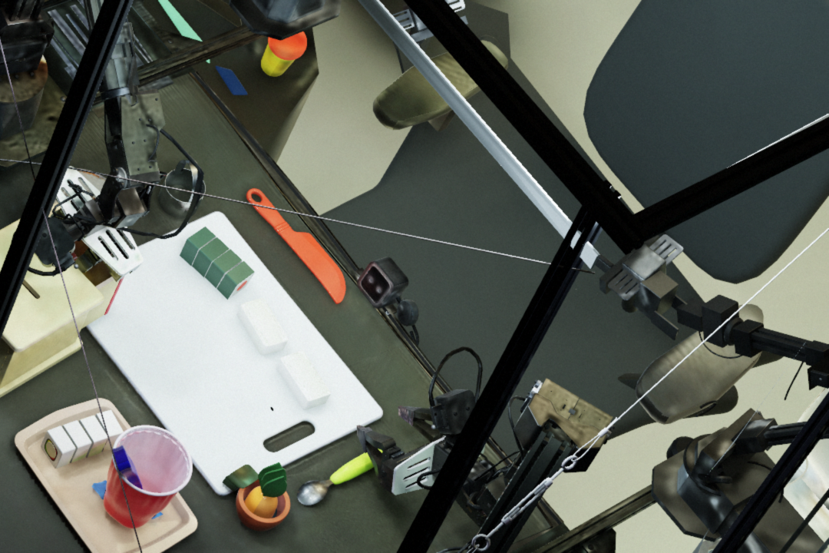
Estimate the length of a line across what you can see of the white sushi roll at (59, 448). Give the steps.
Real size ≈ 5.1 cm
Endpoints: (47, 430), (68, 463)
Size in the image = √((68 − 47)² + (463 − 430)²) = 39 px
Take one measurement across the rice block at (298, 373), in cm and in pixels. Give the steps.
Real size ≈ 7.6 cm
Endpoints: (287, 355), (319, 405)
Size in the image = √((319 − 287)² + (405 − 355)²) = 59 px
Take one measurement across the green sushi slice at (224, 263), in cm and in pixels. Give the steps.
Real size ≈ 5.0 cm
Endpoints: (208, 280), (235, 253)
Size in the image = √((235 − 208)² + (280 − 253)²) = 38 px
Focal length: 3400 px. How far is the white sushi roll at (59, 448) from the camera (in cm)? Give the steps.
Distance = focal length × real size ÷ size in the image = 3400 × 5.1 ÷ 39 = 444.6 cm
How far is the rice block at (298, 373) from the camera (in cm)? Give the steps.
Distance = focal length × real size ÷ size in the image = 3400 × 7.6 ÷ 59 = 438.0 cm
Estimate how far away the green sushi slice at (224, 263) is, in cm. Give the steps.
Distance = focal length × real size ÷ size in the image = 3400 × 5.0 ÷ 38 = 447.4 cm
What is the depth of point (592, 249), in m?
2.978
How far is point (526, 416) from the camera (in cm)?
384.3
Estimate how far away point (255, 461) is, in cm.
425.8
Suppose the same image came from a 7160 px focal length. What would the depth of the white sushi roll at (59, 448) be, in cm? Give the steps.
Distance = focal length × real size ÷ size in the image = 7160 × 5.1 ÷ 39 = 936.3 cm
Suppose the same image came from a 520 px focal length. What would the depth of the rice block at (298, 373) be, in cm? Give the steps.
Distance = focal length × real size ÷ size in the image = 520 × 7.6 ÷ 59 = 67.0 cm
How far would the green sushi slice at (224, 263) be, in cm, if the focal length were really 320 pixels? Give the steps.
Distance = focal length × real size ÷ size in the image = 320 × 5.0 ÷ 38 = 42.1 cm
